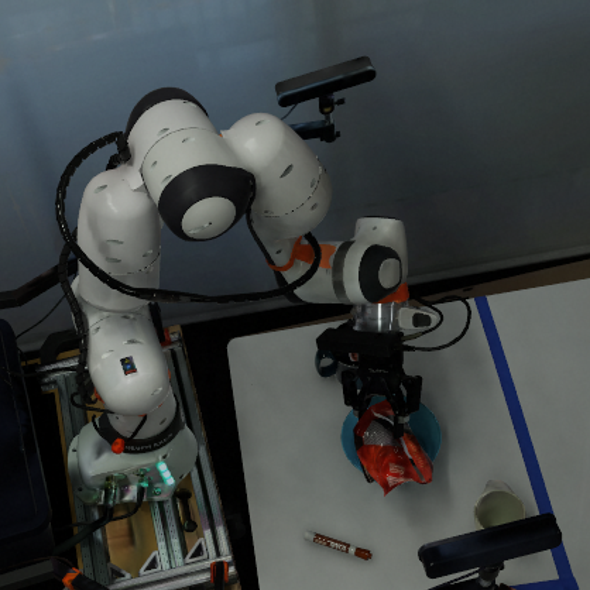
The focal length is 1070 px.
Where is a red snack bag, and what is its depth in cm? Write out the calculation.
Location: (408, 458)
Edge pixels: (363, 415), (406, 482)
Apparent size = √((406 - 363)² + (482 - 415)²) = 80 px
True size ≈ 12.9 cm
Distance = focal length · true size / apparent size = 1070 · 12.9 / 80 = 172.5 cm
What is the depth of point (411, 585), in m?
1.794
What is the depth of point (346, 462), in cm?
193.8
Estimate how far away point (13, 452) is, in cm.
171.1
